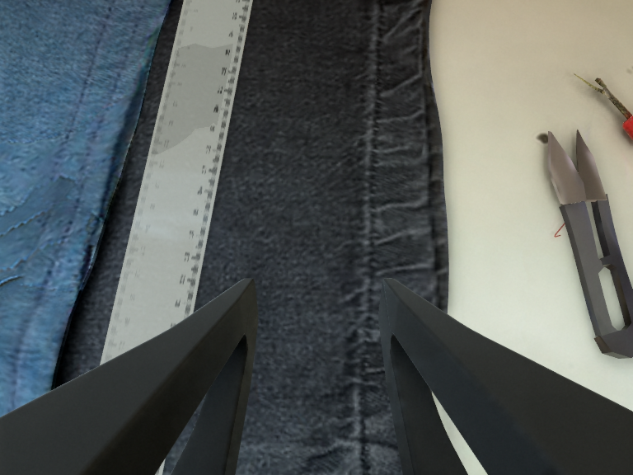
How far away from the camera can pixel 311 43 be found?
0.546ft

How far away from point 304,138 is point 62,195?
0.357ft

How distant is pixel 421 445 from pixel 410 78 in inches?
6.14

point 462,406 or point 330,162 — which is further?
point 330,162

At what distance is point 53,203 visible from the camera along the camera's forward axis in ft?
0.473

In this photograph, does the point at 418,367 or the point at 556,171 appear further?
the point at 556,171

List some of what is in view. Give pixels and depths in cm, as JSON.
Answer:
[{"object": "clear plastic ruler", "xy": [185, 192], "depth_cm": 15.0}, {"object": "red seam ripper", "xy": [621, 108], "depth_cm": 16.3}, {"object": "small black thread snips", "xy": [589, 181], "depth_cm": 16.0}]

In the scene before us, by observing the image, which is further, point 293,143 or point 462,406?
point 293,143

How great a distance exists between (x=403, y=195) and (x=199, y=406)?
0.126 meters

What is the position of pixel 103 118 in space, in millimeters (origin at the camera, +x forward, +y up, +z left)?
(154, 55, 98)

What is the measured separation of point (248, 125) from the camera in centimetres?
15.8

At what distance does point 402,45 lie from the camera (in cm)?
16.7

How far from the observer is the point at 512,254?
156 mm

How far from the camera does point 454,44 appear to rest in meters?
0.173

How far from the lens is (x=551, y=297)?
15.3 cm

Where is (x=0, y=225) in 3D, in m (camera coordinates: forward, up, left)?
(0.141, 0.005, 0.132)

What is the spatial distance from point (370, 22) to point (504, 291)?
0.146 meters

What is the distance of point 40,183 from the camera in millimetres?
146
